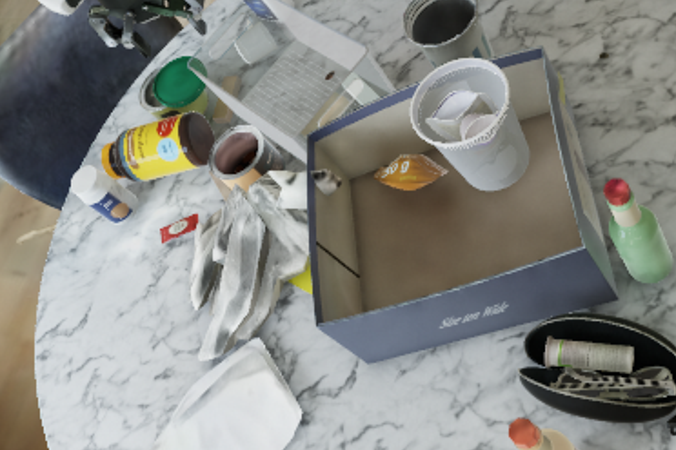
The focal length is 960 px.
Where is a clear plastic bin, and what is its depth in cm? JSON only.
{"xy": [289, 68], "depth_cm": 141.8}
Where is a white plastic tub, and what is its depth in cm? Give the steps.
Location: (491, 167)
Endpoints: (430, 72), (526, 168)
Span in the image = sqrt((526 - 430)**2 + (168 - 72)**2) = 136 px
Physical span ~ 16.5 cm
Depth = focal length * physical span / span in the image = 960 * 16.5 / 136 = 116.5 cm
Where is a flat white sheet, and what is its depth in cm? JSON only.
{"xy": [231, 401], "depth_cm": 117.5}
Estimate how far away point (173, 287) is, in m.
1.313
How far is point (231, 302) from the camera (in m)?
1.211
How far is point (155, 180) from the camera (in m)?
1.432
